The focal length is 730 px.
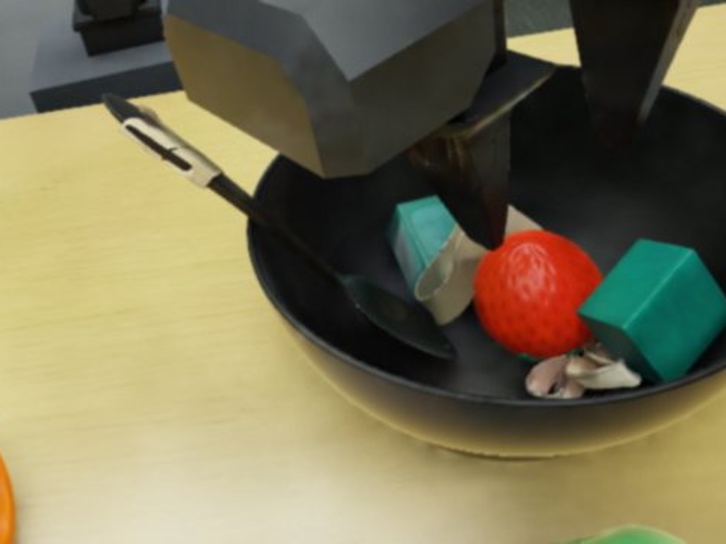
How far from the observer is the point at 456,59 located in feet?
0.426

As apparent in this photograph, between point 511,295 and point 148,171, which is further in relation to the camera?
point 148,171

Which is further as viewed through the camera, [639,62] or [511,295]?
[511,295]

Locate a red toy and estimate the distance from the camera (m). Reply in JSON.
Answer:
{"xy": [545, 298], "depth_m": 0.240}

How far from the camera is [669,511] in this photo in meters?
0.222

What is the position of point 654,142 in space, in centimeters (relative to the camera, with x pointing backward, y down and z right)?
(-28.3, -4.9, 11.0)

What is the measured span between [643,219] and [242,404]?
17.0 centimetres

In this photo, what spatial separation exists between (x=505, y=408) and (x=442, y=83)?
0.082 meters

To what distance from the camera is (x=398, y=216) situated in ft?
0.942

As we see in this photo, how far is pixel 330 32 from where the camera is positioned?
0.382 ft

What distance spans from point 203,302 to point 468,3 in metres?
0.210

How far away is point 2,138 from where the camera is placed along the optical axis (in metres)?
0.438

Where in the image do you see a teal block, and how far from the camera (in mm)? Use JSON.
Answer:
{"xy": [681, 304], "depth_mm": 228}

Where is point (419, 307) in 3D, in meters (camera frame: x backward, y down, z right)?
(-0.285, 0.014, 0.022)

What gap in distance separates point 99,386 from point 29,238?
11.9 centimetres

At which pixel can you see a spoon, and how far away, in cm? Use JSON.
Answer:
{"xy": [413, 324], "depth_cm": 27.0}

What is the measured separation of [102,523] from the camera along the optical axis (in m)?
0.233

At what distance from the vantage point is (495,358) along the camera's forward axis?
266 millimetres

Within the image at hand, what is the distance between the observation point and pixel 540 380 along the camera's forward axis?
0.250m

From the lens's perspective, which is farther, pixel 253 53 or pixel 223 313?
pixel 223 313
